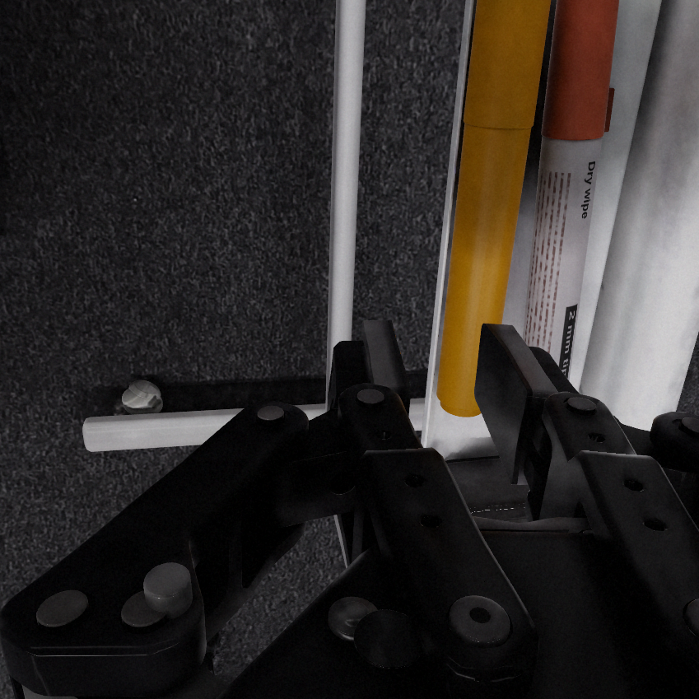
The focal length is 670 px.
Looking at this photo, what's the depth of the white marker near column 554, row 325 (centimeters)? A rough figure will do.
23 cm.
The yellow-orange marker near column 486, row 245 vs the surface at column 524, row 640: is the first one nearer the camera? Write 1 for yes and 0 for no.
0
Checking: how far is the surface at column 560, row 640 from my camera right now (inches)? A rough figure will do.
The surface at column 560, row 640 sits about 3 in away.
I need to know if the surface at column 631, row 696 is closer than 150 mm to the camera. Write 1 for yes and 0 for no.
1
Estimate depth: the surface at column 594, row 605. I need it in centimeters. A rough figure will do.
It's roughly 8 cm from the lens.
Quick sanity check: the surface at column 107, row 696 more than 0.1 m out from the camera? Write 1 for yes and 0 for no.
0
